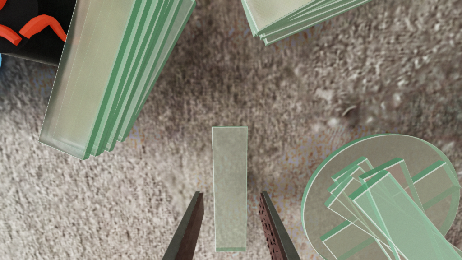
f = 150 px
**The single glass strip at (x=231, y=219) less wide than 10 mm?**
nope

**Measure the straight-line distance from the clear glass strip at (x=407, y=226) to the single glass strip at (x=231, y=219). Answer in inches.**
Looks like 5.0 in.

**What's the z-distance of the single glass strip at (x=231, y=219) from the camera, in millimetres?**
Looks like 133 mm.

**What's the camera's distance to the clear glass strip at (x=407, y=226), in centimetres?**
It's roughly 10.1 cm from the lens.

